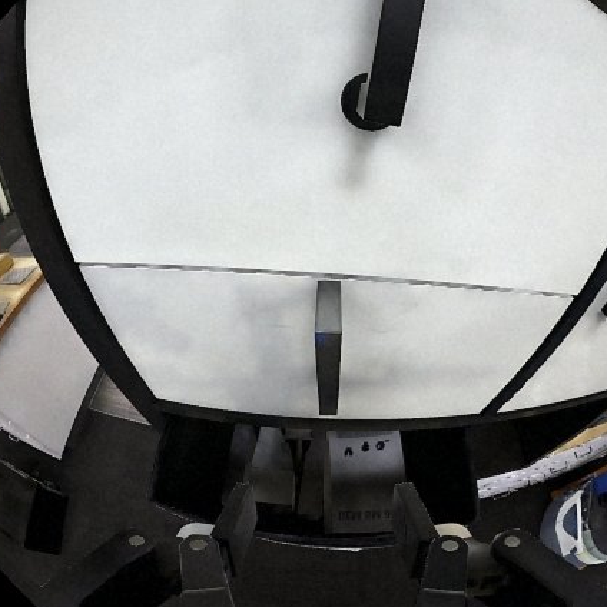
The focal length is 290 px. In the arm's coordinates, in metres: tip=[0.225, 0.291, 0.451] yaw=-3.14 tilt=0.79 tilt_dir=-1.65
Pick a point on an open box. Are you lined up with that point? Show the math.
Open box: at (272, 465)
Spot straight below the gripper: (304, 533)
Offset right in the picture: about -0.053 m
Offset up in the picture: about 0.096 m
Picture right, in the arm's axes = (cos(yaw), sin(yaw)) = (cos(-3.14), sin(-3.14)) = (-1.000, -0.002)
Picture up, in the arm's axes = (-sin(yaw), cos(yaw)) = (0.002, -1.000)
Move = offset right * picture right + offset up * picture up = -0.053 * (-1.000, -0.002) + 0.096 * (0.002, -1.000) = (0.053, -0.096) m
Target = tip + move = (0.225, 0.291) + (0.053, -0.096) = (0.278, 0.195) m
Distance to move = sqrt(0.053^2 + (-0.096)^2) = 0.110 m
Lined up (within 0.02 m)? 0.110 >= 0.02, so no
